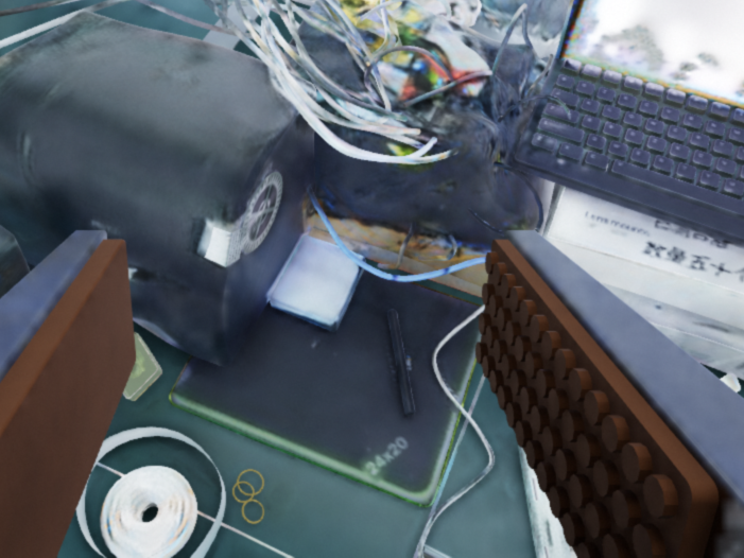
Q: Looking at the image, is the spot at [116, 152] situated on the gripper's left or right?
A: Relative to the end effector, the spot at [116, 152] falls on the left.
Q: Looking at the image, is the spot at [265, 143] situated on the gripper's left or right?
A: Relative to the end effector, the spot at [265, 143] falls on the left.
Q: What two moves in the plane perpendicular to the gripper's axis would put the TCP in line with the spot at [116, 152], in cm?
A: Aligning the claw with the spot at [116, 152] in the end effector's frame takes 13.3 cm to the left and 7.6 cm down.
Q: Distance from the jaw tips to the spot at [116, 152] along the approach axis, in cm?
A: Along the tool axis, the spot at [116, 152] sits beyond the tool tip by 42.2 cm.
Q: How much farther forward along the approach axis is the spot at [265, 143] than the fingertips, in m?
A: Depth-wise, along the approach, the spot at [265, 143] lies in front of the fingers by 0.417 m.
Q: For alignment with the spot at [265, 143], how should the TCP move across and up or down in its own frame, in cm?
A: In gripper coordinates, pointing the fingers straight at the spot at [265, 143] calls for a shift of 1.9 cm to the left and 6.9 cm down.
